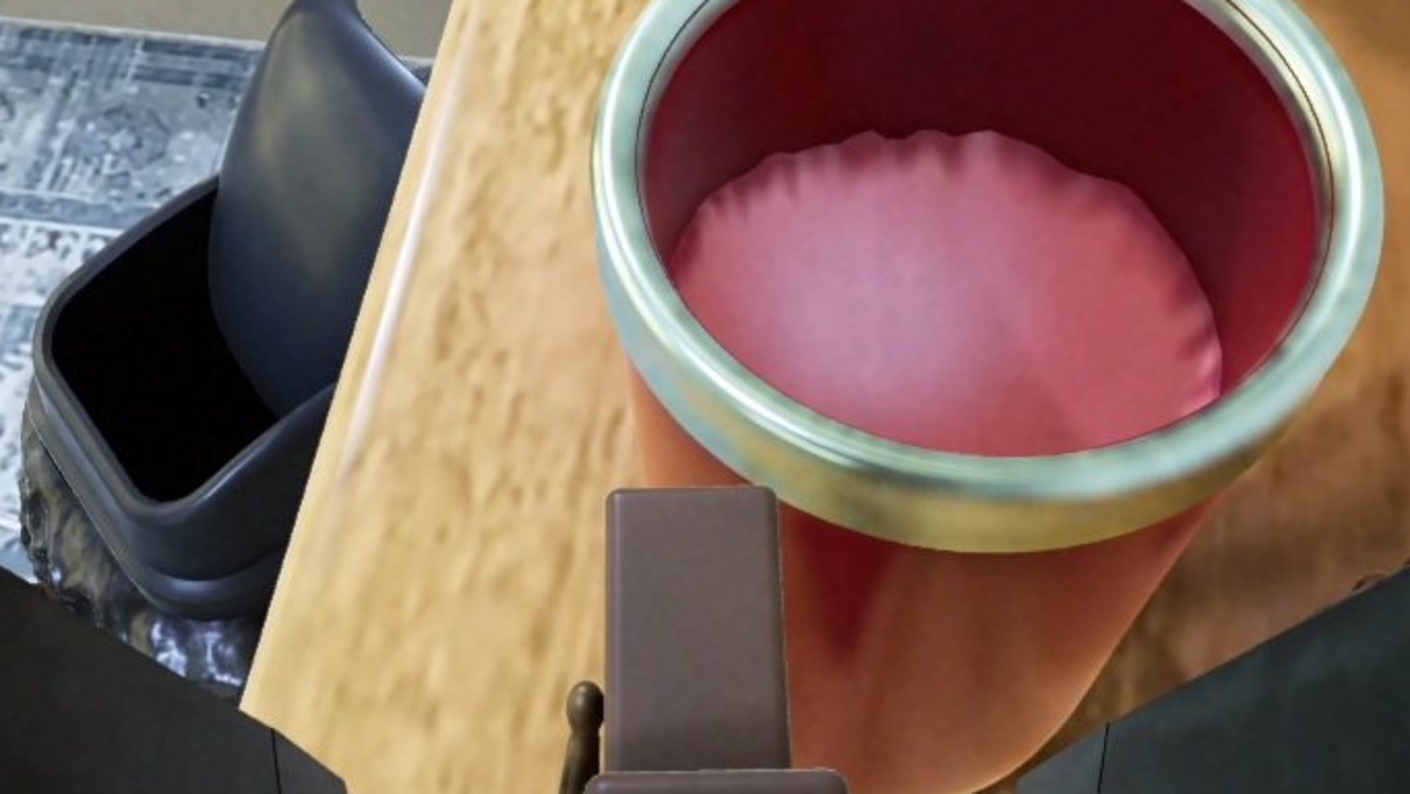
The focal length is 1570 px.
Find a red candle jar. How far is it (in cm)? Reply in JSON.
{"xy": [956, 102], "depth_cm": 18.9}
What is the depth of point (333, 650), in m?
0.25
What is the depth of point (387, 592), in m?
0.25
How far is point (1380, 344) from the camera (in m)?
0.27
